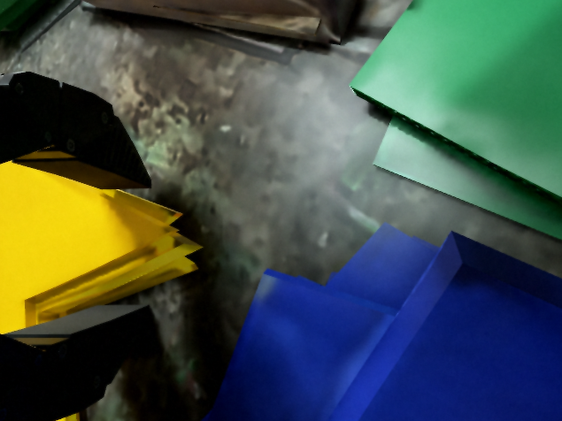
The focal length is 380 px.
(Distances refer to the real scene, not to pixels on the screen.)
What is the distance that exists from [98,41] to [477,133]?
258mm

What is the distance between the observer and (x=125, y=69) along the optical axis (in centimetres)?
24.7

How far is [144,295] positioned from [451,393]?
0.162m

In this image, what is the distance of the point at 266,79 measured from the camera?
0.192 metres

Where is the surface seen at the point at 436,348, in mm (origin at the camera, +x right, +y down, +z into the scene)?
(32, 28, 78)

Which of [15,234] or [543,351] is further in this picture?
[15,234]

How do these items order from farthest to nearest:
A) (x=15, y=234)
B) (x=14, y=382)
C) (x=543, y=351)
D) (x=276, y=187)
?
1. (x=15, y=234)
2. (x=276, y=187)
3. (x=14, y=382)
4. (x=543, y=351)

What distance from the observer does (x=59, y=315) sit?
8.20 inches

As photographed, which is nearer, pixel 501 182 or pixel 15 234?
pixel 501 182

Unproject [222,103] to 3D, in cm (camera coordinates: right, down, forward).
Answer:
(-3.1, -5.7, 20.2)

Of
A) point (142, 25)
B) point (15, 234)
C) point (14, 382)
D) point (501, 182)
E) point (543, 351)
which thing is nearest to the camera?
point (543, 351)

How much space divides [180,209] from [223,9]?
0.106 meters

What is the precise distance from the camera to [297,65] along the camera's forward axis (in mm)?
185

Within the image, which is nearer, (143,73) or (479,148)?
(479,148)

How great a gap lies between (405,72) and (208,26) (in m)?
0.130

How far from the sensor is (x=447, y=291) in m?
0.080

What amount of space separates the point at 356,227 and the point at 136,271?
0.344 feet

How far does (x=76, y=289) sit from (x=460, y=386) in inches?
7.22

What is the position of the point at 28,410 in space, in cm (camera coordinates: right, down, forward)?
(-7.3, 5.8, 11.0)

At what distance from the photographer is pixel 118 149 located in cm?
16.6

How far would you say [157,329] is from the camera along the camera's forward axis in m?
0.189

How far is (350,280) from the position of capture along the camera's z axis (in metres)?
0.115

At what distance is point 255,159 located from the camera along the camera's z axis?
7.26 inches
